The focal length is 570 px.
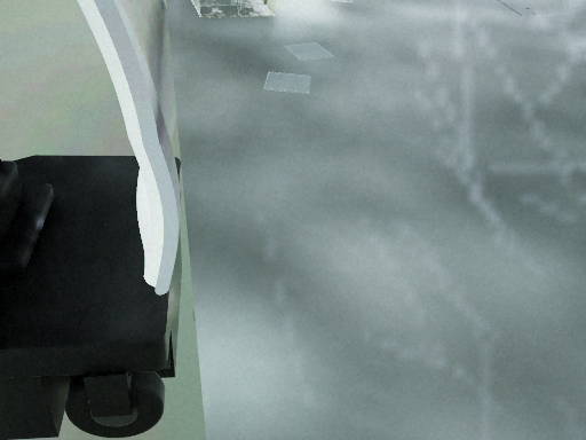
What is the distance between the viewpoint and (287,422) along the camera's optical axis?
30.4 cm

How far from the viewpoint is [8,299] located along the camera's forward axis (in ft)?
3.134

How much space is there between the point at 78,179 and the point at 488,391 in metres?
1.108

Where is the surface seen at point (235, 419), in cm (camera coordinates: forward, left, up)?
(30.3, 3.1, -10.7)

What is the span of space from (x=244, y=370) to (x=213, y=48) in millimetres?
501

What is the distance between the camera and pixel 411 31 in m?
0.830

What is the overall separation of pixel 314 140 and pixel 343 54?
0.236m

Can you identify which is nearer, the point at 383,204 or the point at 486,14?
the point at 383,204

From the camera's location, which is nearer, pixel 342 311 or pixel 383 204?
pixel 342 311

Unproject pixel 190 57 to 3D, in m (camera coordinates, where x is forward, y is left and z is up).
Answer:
(0.691, 0.125, 0.197)

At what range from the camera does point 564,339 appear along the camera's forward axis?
0.367 meters

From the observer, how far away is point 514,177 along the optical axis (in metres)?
0.524

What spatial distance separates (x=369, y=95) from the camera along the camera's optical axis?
642 millimetres

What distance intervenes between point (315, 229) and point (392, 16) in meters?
0.563

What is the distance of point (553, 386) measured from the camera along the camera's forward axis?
0.336 meters

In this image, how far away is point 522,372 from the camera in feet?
1.124

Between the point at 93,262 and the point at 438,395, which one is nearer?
the point at 438,395

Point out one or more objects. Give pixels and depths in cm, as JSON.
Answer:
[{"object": "clear short divider", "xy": [307, 53], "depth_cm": 72.7}]
